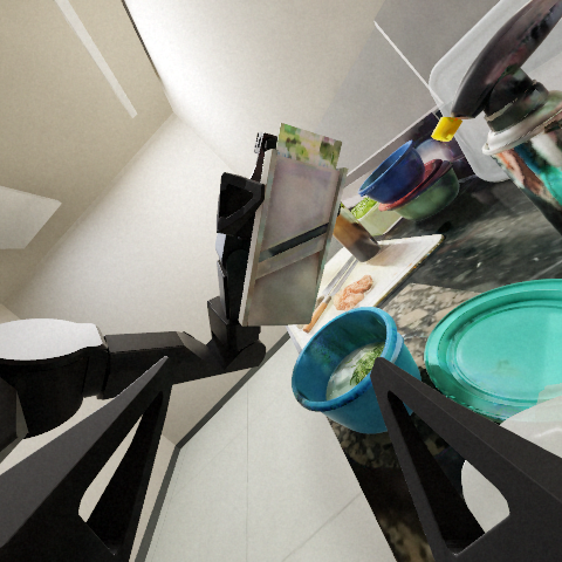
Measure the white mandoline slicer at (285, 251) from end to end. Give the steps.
Real size: about 19.4 cm
Endpoints: (268, 325), (313, 132)
Apparent size = sqrt((313 - 268)^2 + (325 - 132)^2) = 198 px
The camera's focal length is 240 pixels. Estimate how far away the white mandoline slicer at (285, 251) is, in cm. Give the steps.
Depth = focal length * real size / apparent size = 240 * 19.4 / 198 = 23.5 cm
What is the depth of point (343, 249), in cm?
100.7
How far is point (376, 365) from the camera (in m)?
0.114
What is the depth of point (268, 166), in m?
0.207
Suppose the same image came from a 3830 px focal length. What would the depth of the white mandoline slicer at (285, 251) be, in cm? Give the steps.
Depth = focal length * real size / apparent size = 3830 * 19.4 / 198 = 375.3 cm
